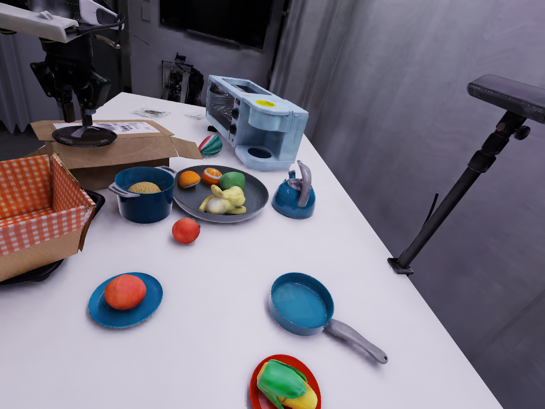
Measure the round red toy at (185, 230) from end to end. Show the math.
True size ≈ 5.6 cm
Endpoints: (176, 240), (196, 220)
Size in the image = √((196 − 176)² + (240 − 220)²) = 28 px
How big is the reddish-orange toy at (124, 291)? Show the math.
True size ≈ 5.2 cm
Endpoints: (115, 278), (135, 307)
Size in the image = √((135 − 115)² + (307 − 278)²) = 35 px
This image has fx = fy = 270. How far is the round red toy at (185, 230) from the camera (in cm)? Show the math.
Depth = focal length × true size / size in the image = 270 × 5.6 / 28 = 54.0 cm
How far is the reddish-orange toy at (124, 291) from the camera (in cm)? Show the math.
Depth = focal length × true size / size in the image = 270 × 5.2 / 35 = 40.1 cm
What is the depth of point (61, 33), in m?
0.376
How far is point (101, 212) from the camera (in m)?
0.569
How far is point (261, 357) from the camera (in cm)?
39.1
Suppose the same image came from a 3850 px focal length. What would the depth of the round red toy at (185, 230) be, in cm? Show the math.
Depth = focal length × true size / size in the image = 3850 × 5.6 / 28 = 770.0 cm
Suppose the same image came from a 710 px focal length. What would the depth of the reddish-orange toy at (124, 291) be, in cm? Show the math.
Depth = focal length × true size / size in the image = 710 × 5.2 / 35 = 105.5 cm
